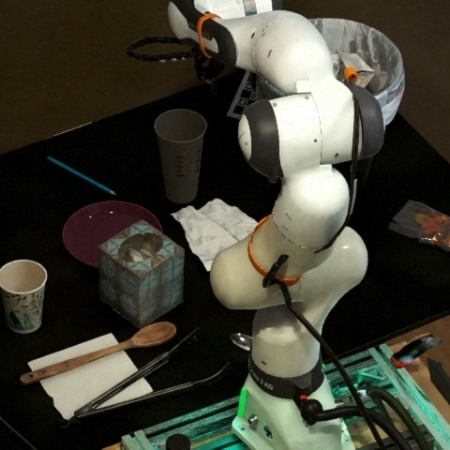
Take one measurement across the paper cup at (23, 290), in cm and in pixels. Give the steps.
Real size ≈ 13.4 cm
Edge pixels: (23, 259), (23, 333)
Size in the image = 333 - 259 = 74 px
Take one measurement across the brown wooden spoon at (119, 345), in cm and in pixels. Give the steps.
Real size ≈ 30.2 cm
Edge pixels: (19, 379), (176, 327)
Size in the image = √((176 - 19)² + (379 - 327)²) = 165 px
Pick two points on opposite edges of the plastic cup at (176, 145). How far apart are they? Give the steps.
Real size ≈ 18.2 cm
Edge pixels: (169, 199), (182, 108)
Size in the image = √((182 - 169)² + (199 - 108)²) = 92 px
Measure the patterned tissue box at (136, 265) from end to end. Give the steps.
Real size ≈ 17.3 cm
Edge pixels: (116, 234), (166, 312)
Size in the image = √((166 - 116)² + (312 - 234)²) = 93 px
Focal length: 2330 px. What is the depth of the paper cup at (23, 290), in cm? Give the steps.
Distance from the camera = focal length · real size / size in the image = 2330 · 13.4 / 74 = 421.9 cm
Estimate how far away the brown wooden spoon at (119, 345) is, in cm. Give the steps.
Distance from the camera = focal length · real size / size in the image = 2330 · 30.2 / 165 = 426.5 cm
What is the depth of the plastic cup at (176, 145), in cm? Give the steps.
Distance from the camera = focal length · real size / size in the image = 2330 · 18.2 / 92 = 460.9 cm
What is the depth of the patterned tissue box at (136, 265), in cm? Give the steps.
Distance from the camera = focal length · real size / size in the image = 2330 · 17.3 / 93 = 433.4 cm
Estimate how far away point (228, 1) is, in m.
3.722
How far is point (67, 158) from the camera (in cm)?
457.4
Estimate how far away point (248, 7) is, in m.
3.728
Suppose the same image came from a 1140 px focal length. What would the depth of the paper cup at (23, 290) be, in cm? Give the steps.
Distance from the camera = focal length · real size / size in the image = 1140 · 13.4 / 74 = 206.4 cm
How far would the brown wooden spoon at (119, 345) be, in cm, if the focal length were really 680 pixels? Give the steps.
Distance from the camera = focal length · real size / size in the image = 680 · 30.2 / 165 = 124.5 cm
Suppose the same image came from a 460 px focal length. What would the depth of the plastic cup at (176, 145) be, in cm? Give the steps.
Distance from the camera = focal length · real size / size in the image = 460 · 18.2 / 92 = 91.0 cm
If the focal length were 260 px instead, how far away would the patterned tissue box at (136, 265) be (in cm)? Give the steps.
Distance from the camera = focal length · real size / size in the image = 260 · 17.3 / 93 = 48.4 cm
